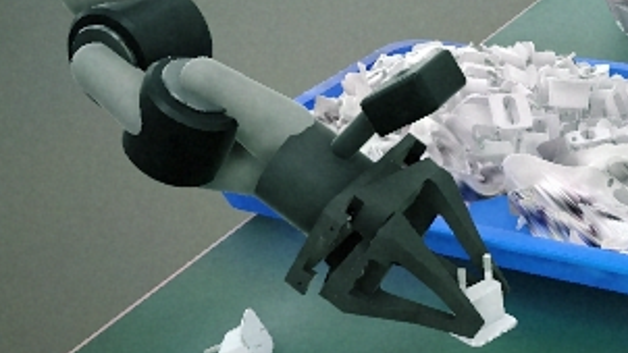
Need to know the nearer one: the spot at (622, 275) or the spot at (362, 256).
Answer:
the spot at (362, 256)
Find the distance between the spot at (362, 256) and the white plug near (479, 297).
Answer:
roughly 7 centimeters
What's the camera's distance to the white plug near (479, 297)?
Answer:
roughly 65 centimeters
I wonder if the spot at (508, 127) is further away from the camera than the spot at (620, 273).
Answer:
yes
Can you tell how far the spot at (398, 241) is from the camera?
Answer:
roughly 62 centimeters
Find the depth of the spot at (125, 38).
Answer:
roughly 66 centimeters
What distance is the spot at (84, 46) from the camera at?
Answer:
roughly 67 centimeters
